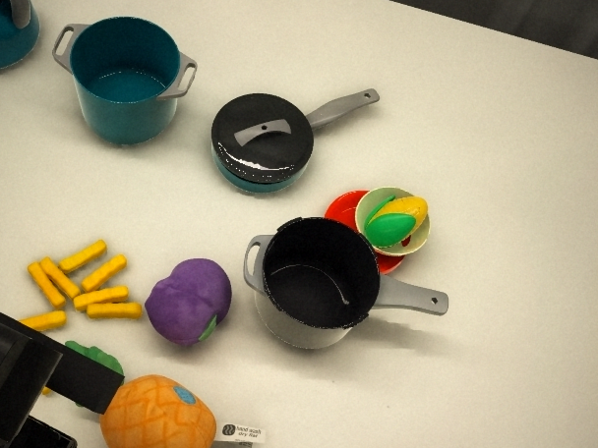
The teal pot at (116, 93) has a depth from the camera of 891 mm.
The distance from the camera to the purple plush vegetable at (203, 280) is 736 mm.
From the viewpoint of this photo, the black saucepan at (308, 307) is 805 mm away.
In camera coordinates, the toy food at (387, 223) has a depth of 804 mm.
